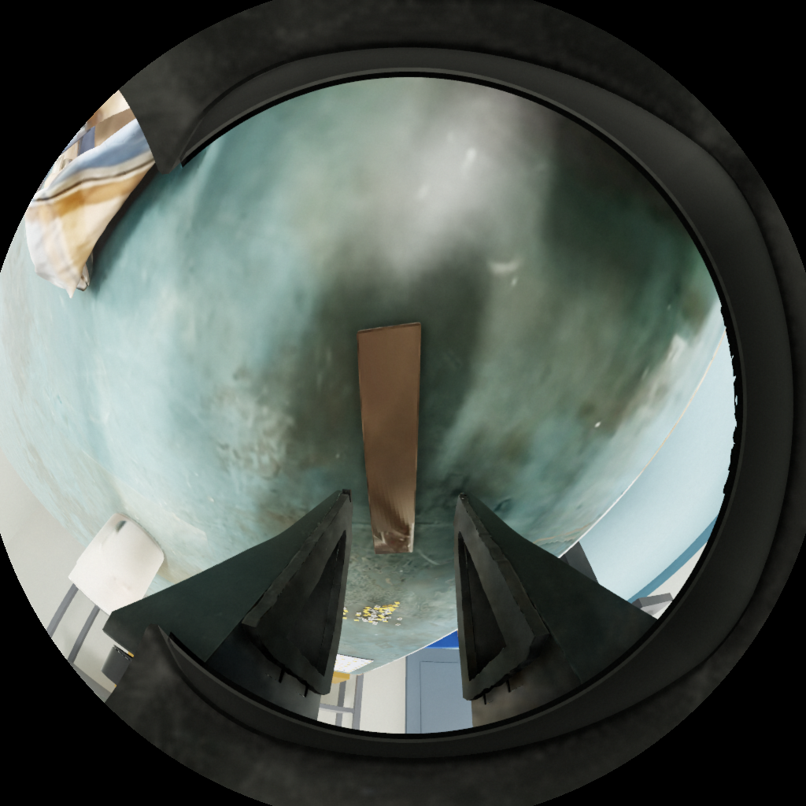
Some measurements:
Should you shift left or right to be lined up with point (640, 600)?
Right

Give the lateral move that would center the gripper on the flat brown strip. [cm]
Left: 0.5 cm

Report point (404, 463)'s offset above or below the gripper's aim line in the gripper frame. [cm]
Up: 1.3 cm

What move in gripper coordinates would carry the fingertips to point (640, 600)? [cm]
Right: 23.6 cm; down: 17.9 cm; forward: 1.1 cm

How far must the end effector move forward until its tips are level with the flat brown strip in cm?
0.7 cm

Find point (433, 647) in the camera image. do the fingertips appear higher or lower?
Higher

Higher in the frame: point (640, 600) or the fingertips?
The fingertips

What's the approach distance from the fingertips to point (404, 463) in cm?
0.8 cm

